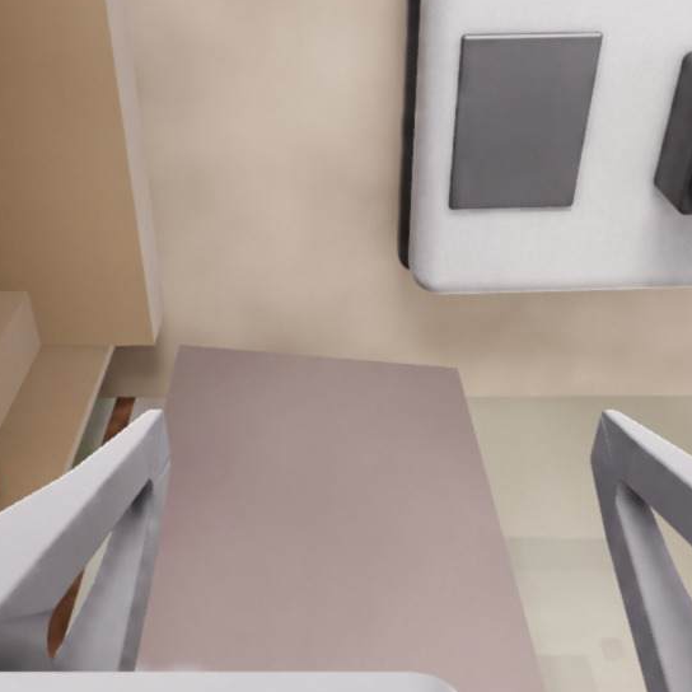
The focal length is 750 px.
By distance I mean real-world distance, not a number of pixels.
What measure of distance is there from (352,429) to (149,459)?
0.868 meters

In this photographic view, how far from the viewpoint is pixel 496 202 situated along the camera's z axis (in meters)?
0.891

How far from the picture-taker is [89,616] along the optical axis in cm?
13.3

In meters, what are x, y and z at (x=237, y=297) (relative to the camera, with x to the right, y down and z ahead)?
(-0.172, -0.077, 1.183)

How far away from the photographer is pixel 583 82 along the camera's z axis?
81.3 centimetres

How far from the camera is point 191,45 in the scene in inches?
37.81

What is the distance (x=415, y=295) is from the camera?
1196 millimetres

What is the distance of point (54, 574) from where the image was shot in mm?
100

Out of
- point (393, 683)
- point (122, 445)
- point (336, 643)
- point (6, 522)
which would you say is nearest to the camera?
point (393, 683)

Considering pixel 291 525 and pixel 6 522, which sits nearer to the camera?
pixel 6 522

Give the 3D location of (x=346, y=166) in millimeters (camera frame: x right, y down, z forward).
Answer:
(1, -256, 1065)

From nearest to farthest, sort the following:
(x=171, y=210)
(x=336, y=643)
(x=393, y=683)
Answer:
(x=393, y=683) → (x=336, y=643) → (x=171, y=210)

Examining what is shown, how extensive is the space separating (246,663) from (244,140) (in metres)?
0.670

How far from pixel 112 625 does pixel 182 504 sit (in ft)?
2.469

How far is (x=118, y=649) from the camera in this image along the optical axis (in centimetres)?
13.0

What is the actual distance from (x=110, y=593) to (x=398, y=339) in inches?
43.98

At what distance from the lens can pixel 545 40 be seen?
30.92 inches

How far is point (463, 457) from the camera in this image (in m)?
0.989

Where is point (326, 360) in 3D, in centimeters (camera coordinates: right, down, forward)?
(-3.0, 2.2, 112.2)

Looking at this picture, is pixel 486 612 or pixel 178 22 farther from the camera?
pixel 178 22

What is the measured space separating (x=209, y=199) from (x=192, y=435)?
13.89 inches

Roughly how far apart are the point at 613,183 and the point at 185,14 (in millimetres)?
570

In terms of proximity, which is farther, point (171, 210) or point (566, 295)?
point (566, 295)
